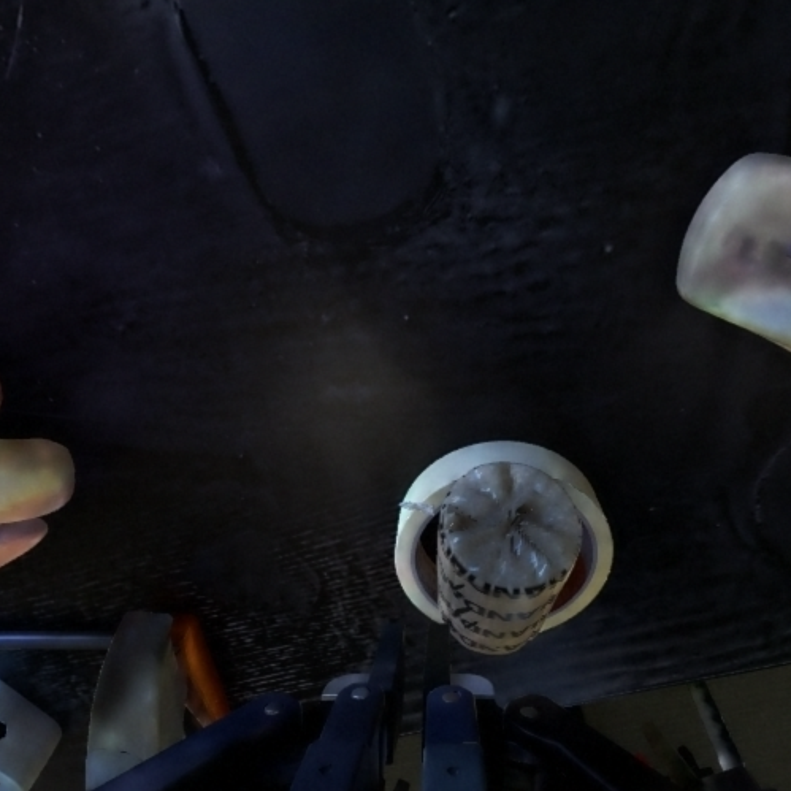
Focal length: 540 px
1. what's the forward distance to the pen at column 29, row 638 from the fingertips along the tool axis
Something like 3.9 inches.
2. In the gripper's frame, what is the left/right and up/down move toward the spot at column 614, row 149?
2.7 inches right and 6.7 inches up should do it.
3. fingertips to the spot at column 666, row 485 under 7 inches?
yes
4. Need the left-right offset of the pen at column 29, row 638 wrt the fingertips.
Best guess: 8.1 inches left.
5. What forward advance puts the fingertips level with the spot at column 614, row 149?
0.7 inches in the pointing direction.
